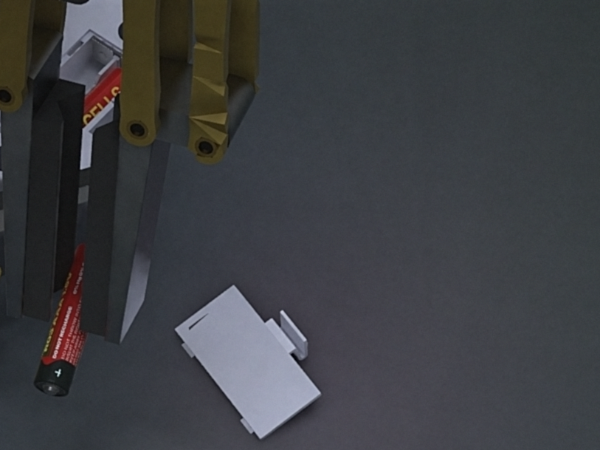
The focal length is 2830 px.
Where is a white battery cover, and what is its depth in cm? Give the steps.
Location: (240, 358)
Edges: (218, 385), (295, 325)
Size in the image = sqrt((295 - 218)^2 + (385 - 325)^2) = 98 px
Actual size ≈ 3.0 cm
Distance from the camera = focal length * actual size / size in the image = 2830 * 3.0 / 98 = 86.6 cm
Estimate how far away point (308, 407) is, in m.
0.876
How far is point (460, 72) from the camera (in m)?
0.948
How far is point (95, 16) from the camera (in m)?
0.919
